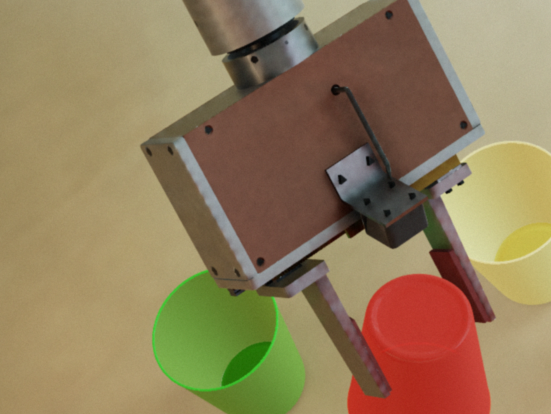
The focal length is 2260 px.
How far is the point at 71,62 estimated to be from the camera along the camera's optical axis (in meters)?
1.503

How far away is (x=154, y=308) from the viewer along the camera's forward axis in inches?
54.89

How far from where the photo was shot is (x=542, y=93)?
137.0cm

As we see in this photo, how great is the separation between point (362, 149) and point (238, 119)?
67 mm

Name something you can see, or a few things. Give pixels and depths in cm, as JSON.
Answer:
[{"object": "green plastic cup", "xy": [264, 374], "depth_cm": 127.0}]

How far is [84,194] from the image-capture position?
145.1 centimetres

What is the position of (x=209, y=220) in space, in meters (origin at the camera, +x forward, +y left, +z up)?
(1.085, 0.032, -0.007)

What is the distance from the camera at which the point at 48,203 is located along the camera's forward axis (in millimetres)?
1457

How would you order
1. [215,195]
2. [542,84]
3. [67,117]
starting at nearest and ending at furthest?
1. [215,195]
2. [542,84]
3. [67,117]

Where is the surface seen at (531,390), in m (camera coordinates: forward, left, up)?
(1.284, -0.146, -0.104)

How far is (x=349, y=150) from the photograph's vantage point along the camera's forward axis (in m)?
1.109

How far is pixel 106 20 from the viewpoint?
1509mm

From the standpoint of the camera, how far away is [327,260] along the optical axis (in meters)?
1.368

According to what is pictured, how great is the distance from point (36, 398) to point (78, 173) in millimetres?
155

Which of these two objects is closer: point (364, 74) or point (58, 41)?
point (364, 74)

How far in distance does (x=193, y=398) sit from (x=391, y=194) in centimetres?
30.4

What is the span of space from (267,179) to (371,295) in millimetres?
272

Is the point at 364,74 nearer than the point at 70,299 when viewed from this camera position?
Yes
